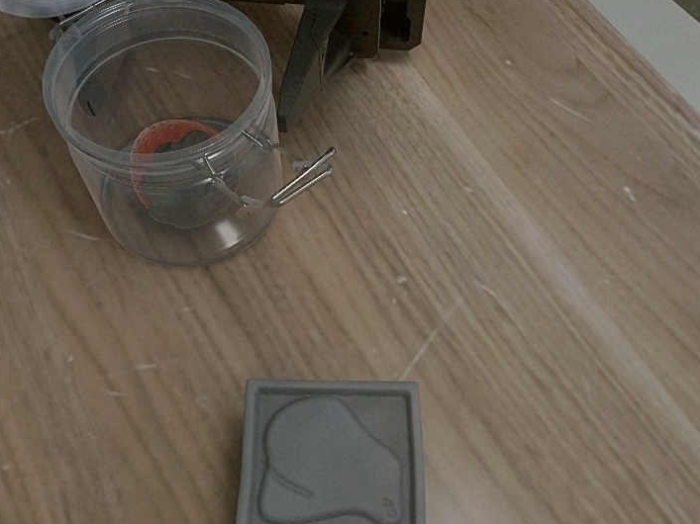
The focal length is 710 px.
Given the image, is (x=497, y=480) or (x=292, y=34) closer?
(x=497, y=480)

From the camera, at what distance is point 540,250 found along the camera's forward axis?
310 mm

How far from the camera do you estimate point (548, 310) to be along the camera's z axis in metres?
0.297

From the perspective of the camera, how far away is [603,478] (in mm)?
265

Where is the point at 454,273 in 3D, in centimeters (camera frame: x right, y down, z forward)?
(4.5, 0.5, 30.4)

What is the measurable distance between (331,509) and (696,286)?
192 mm

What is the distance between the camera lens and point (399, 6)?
0.345m

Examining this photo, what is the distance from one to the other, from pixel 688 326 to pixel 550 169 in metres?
0.091

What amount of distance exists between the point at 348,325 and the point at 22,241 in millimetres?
145

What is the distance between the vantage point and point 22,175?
323 millimetres

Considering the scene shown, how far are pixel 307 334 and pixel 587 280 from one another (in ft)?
0.398

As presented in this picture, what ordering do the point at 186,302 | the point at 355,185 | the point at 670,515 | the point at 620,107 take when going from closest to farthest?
the point at 670,515
the point at 186,302
the point at 355,185
the point at 620,107

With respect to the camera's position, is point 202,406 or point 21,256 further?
point 21,256

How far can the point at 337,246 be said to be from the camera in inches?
12.16

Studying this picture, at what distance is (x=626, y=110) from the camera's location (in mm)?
349

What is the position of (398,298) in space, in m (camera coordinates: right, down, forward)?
(0.020, 0.015, 0.298)

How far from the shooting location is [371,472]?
0.210 metres
